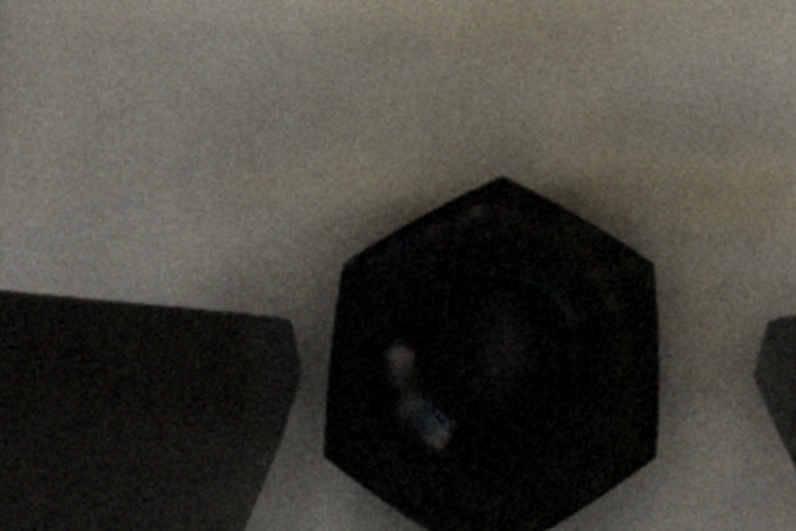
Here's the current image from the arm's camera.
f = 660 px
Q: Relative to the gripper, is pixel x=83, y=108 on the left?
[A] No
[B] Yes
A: [B] Yes
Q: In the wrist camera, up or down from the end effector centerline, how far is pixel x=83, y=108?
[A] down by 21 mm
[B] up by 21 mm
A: [B] up by 21 mm
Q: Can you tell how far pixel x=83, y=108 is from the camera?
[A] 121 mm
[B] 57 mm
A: [A] 121 mm
